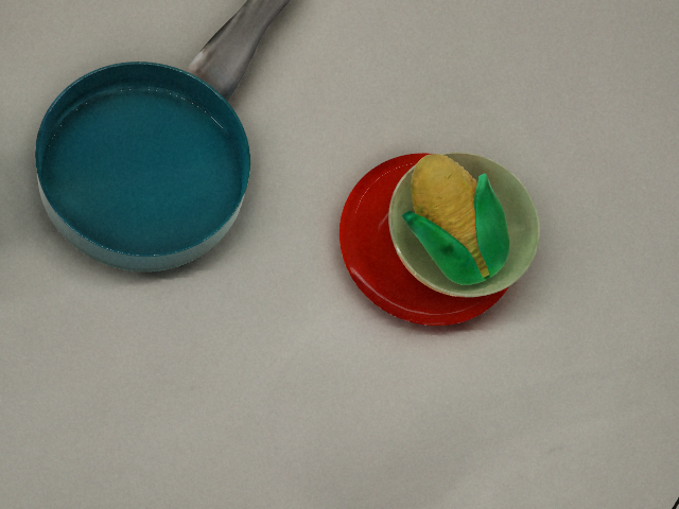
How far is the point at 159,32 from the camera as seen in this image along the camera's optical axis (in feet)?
3.324

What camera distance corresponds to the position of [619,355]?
979 millimetres

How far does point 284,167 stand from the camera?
99.4cm

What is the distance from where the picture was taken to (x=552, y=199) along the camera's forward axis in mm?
1008

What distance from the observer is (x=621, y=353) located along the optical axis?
980 mm

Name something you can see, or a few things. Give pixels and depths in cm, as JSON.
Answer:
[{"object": "teal frying pan", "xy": [111, 147], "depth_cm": 98.1}]

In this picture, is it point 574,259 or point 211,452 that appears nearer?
point 211,452

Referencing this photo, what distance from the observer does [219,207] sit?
3.205 ft

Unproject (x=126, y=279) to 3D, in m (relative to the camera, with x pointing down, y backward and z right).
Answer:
(0.013, -0.958, -0.113)

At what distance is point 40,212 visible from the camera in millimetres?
965

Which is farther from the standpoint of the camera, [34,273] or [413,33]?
[413,33]

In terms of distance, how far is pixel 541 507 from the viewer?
94.3cm

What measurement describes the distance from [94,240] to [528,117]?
10.10 inches

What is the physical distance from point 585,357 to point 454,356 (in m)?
0.072

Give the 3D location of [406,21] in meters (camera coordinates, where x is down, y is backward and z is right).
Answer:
(-0.134, -1.037, 0.039)

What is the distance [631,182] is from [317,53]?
7.58 inches

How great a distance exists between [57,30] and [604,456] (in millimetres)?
381

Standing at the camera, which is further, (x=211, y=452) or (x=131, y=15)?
(x=131, y=15)
